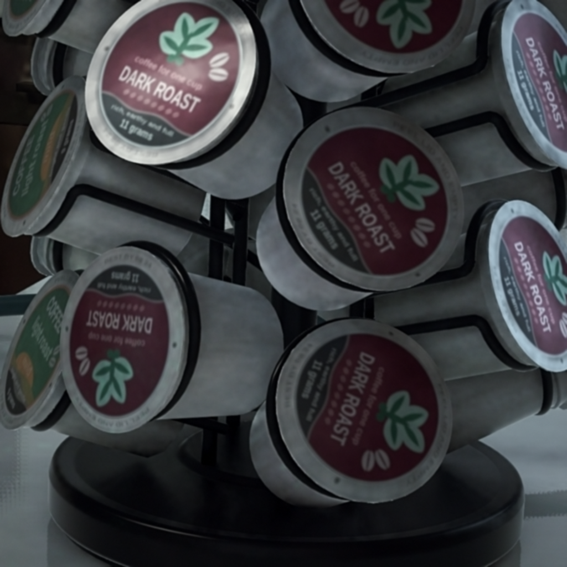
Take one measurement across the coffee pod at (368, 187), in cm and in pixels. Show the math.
Actual size ≈ 5.0 cm
Edge pixels: (331, 113), (416, 284)
Size in pixels = √((416 - 331)² + (284 - 113)²) = 191 px
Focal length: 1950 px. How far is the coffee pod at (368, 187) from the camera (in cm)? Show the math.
Distance from the camera = focal length · actual size / size in pixels = 1950 · 5.0 / 191 = 51.0 cm
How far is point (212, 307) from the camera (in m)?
0.526
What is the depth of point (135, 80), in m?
0.512
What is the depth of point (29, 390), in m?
0.566
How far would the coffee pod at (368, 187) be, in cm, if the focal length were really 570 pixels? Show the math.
Distance from the camera = focal length · actual size / size in pixels = 570 · 5.0 / 191 = 14.9 cm
